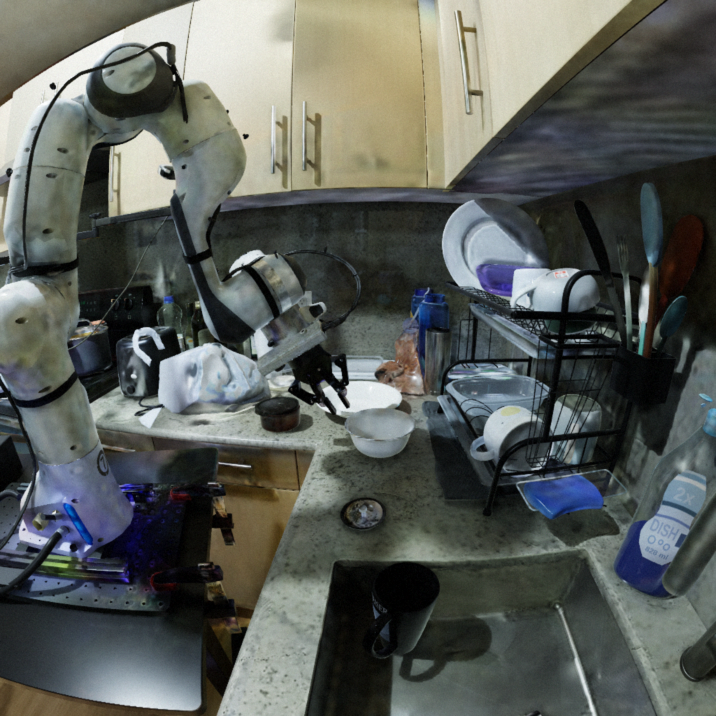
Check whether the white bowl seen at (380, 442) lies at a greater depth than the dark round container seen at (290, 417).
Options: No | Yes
No

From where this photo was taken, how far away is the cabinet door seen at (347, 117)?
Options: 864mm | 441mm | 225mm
864mm

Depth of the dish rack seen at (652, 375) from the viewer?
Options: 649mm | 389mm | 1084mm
389mm

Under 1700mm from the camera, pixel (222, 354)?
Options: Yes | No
Yes

